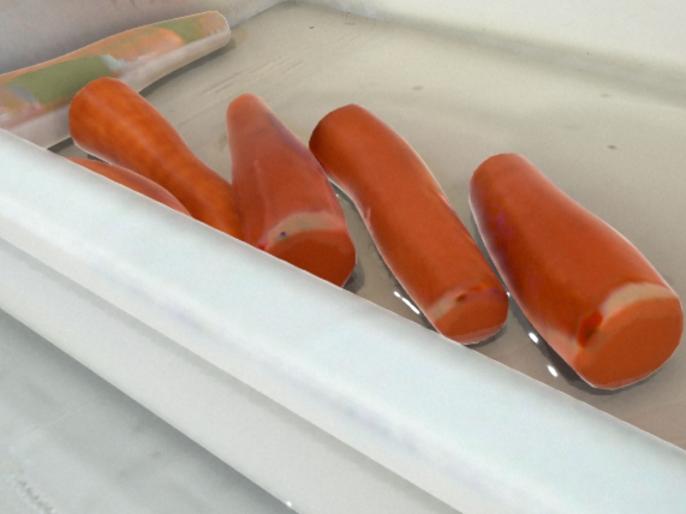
Operator: What's the spatial distance between pixel [388, 267] and the blunt orange carrot at [600, 314]?
Robot: ~2.9 inches.
Operator: Determine whether the blunt orange carrot at [600, 314] is positioned at a distance of less than 20 inches from the camera.
Robot: Yep.
Operator: Could you estimate how far pixel [294, 231] is from the camera?
Robot: ~9.3 inches.
